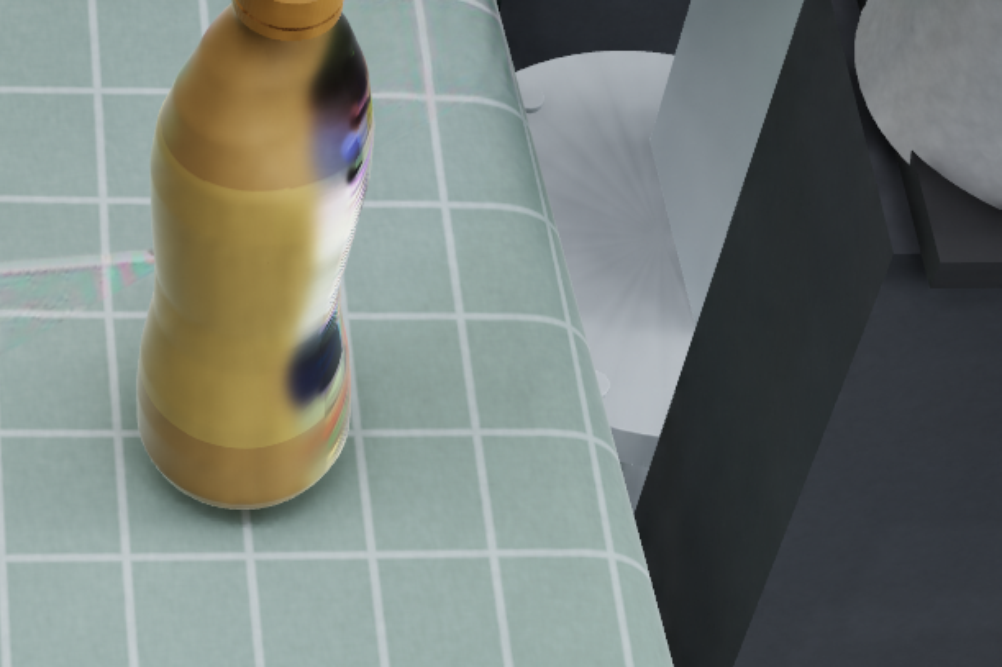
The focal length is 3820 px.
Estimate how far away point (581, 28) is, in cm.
196.6
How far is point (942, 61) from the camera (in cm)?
130.3
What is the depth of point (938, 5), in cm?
129.9
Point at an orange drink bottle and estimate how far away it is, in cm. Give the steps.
Location: (218, 233)
Edges: (154, 249), (345, 265)
Span in pixels = √((345 - 154)² + (265 - 249)²) = 192 px
Real span ≈ 5.7 cm
Depth = focal length · real span / span in pixels = 3820 · 5.7 / 192 = 113.4 cm
